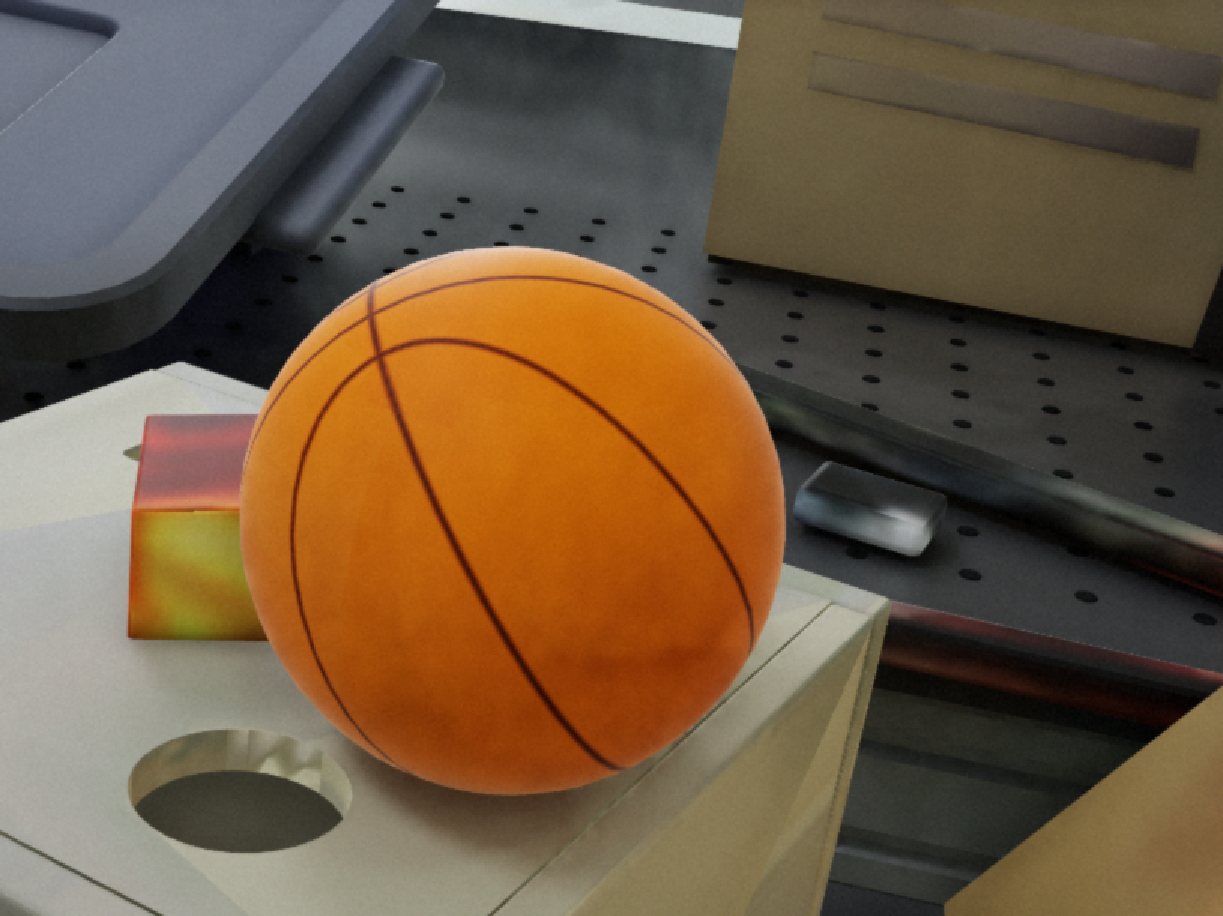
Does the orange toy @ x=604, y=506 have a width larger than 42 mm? yes
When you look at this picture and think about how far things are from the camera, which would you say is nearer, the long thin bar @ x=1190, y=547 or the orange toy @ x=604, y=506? the orange toy
